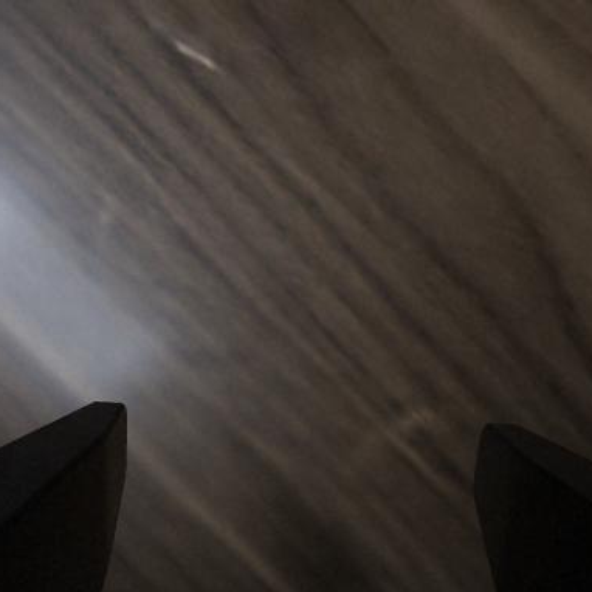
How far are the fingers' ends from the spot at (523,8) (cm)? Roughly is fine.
approx 11 cm

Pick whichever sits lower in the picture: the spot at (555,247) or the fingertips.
The fingertips are lower in the picture.

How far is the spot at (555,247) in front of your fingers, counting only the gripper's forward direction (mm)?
Still 63 mm.

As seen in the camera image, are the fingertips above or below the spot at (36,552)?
The fingertips appear above the spot at (36,552) in the camera image.

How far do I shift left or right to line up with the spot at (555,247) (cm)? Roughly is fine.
5 cm to the right.

